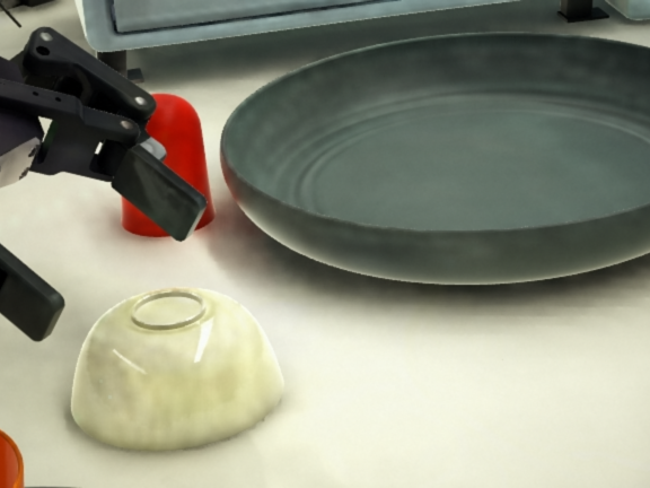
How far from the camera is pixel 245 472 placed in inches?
23.39

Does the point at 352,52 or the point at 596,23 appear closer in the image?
the point at 352,52

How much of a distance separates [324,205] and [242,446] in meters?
0.20

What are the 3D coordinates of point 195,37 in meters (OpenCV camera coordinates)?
(-0.073, -0.116, 0.947)

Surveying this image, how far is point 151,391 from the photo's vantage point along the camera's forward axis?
0.60 meters

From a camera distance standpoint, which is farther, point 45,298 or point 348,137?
point 348,137

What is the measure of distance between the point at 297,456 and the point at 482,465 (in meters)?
0.07

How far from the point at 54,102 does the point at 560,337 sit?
0.720 ft

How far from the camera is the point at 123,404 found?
23.96 inches

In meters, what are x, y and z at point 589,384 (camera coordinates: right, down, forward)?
(0.100, 0.053, 0.634)

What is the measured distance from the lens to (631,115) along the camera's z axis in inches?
33.48

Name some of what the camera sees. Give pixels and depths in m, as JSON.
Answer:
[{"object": "upturned white bowl", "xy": [142, 389], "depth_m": 0.606}, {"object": "grey plate", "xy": [539, 129], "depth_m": 0.846}]

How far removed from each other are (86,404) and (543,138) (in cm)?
31.2

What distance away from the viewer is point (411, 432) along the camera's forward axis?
612 millimetres

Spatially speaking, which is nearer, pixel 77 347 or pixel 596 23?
pixel 77 347

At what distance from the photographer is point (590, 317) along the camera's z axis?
0.68 metres

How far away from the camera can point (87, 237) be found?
2.566ft

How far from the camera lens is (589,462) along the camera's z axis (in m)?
0.59
